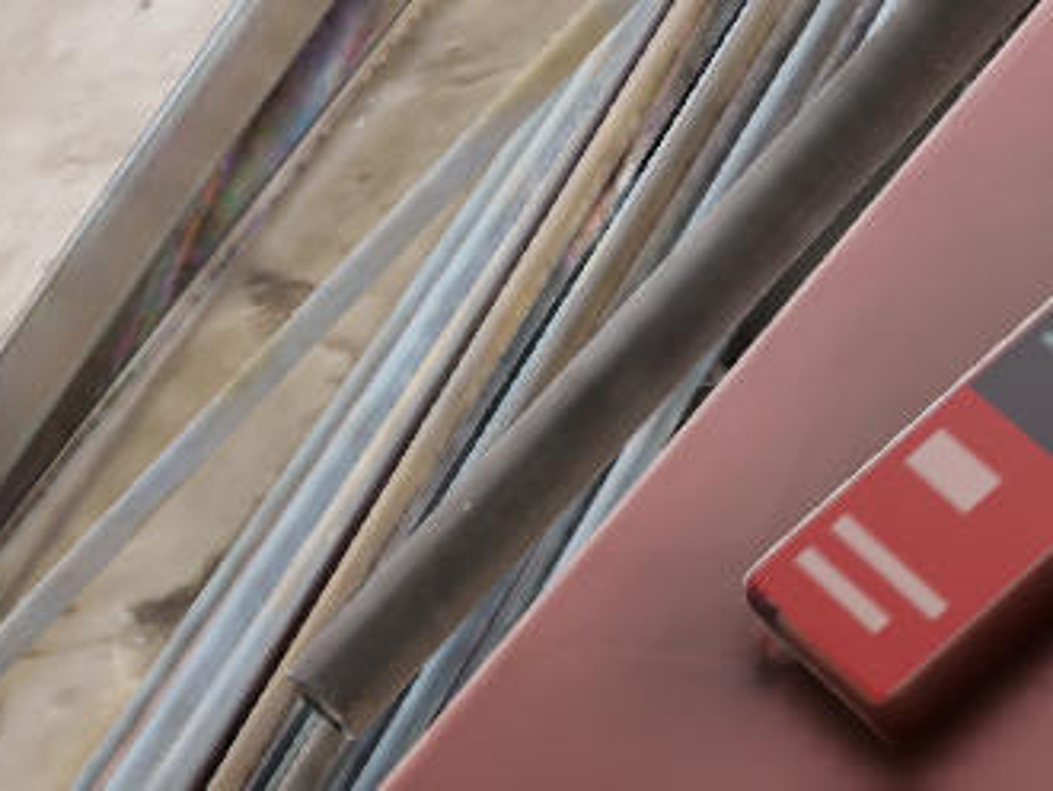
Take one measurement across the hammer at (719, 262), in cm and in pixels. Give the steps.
Real size: about 2.7 cm
Edge pixels: (689, 235), (759, 299)
Size in pixels = sqrt((759 - 689)^2 + (299 - 235)^2) = 95 px
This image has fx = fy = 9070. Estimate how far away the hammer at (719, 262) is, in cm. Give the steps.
Distance from the camera = focal length * real size / size in pixels = 9070 * 2.7 / 95 = 257.8 cm
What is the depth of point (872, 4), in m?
2.95
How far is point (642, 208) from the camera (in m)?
2.91
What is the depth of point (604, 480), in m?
2.86
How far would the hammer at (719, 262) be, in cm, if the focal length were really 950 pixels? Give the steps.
Distance from the camera = focal length * real size / size in pixels = 950 * 2.7 / 95 = 27.0 cm
